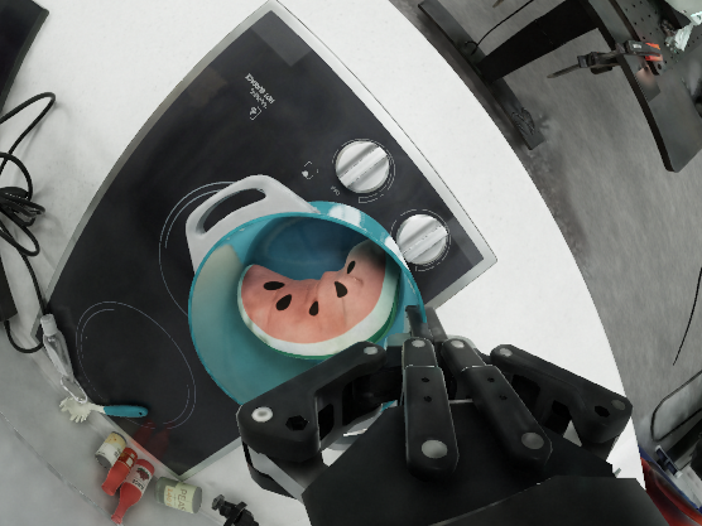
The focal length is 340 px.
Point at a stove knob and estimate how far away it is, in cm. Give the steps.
Location: (412, 244)
Endpoints: (403, 222), (438, 256)
Size in pixels = √((438 − 403)² + (256 − 222)²) = 49 px
Actual size ≈ 4.1 cm
Distance = focal length × actual size / size in pixels = 340 × 4.1 / 49 = 28.4 cm
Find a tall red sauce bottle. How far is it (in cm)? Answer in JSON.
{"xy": [140, 478], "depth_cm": 35.7}
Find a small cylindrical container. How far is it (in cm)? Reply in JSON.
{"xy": [109, 459], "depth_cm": 32.9}
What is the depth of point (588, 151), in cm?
102.8
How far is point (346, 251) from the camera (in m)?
0.218
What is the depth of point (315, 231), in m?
0.214
